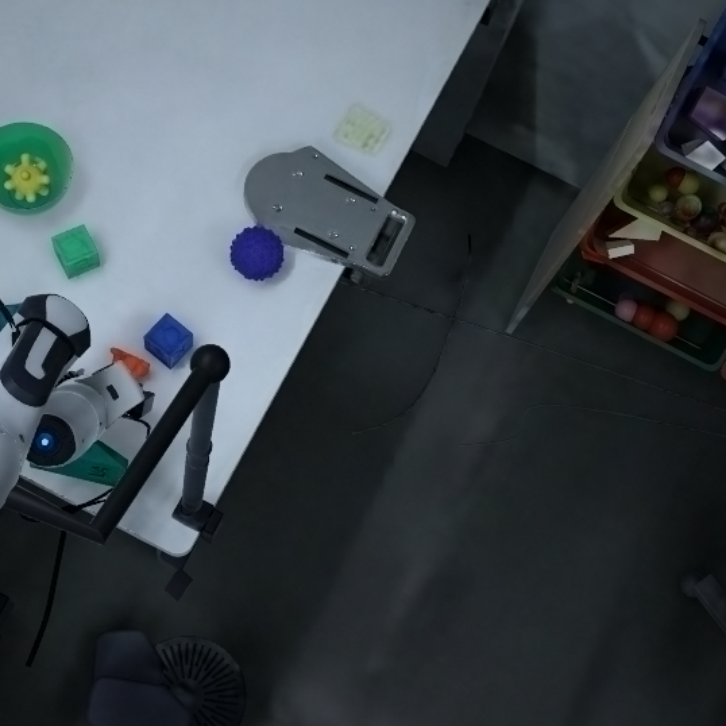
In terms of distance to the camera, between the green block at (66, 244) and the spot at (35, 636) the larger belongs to the spot at (35, 636).
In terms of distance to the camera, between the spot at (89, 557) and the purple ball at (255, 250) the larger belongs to the spot at (89, 557).
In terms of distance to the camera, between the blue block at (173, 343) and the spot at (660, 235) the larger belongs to the spot at (660, 235).
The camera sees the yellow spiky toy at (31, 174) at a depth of 1.90 m.
